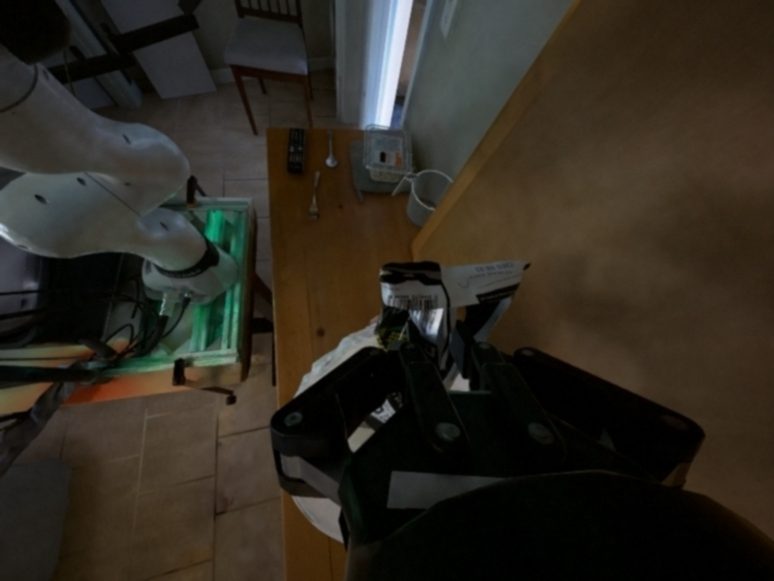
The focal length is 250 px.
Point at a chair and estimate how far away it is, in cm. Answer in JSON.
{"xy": [293, 66], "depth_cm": 149.8}
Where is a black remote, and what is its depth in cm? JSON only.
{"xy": [298, 165], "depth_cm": 74.7}
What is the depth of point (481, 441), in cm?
7.3
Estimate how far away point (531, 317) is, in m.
0.356
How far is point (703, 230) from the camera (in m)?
0.196
